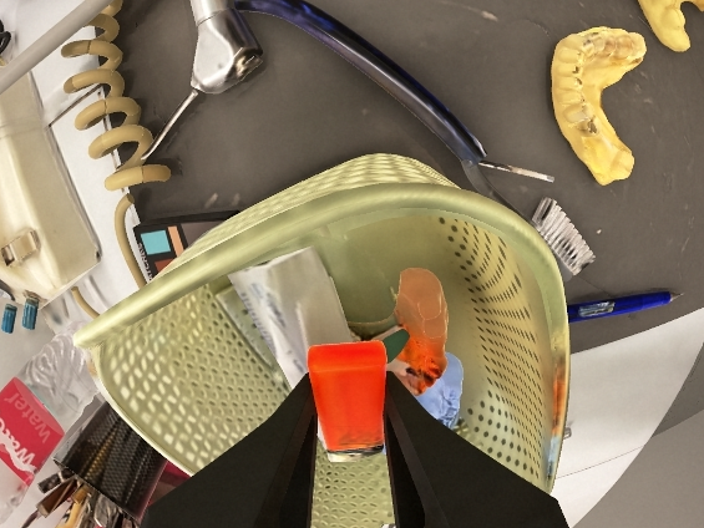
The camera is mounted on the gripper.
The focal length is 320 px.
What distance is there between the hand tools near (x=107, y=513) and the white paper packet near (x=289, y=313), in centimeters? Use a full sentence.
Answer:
Measured in 3D, the distance from the hand tools near (x=107, y=513) to the white paper packet near (x=289, y=313) is 21.0 cm.
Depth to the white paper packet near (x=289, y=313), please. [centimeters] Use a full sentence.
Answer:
From where the picture was taken, the white paper packet near (x=289, y=313) is about 12.4 cm away.
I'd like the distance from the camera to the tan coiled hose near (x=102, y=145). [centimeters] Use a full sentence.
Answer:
The tan coiled hose near (x=102, y=145) is at a depth of 9.8 cm.
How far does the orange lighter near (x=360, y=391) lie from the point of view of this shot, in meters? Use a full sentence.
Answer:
Measured from the camera, the orange lighter near (x=360, y=391) is 0.092 m away.
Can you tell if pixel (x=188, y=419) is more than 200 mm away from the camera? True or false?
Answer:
false
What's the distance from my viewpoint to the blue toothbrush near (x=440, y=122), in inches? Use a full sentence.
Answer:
Measured from the camera, the blue toothbrush near (x=440, y=122) is 4.1 in away.
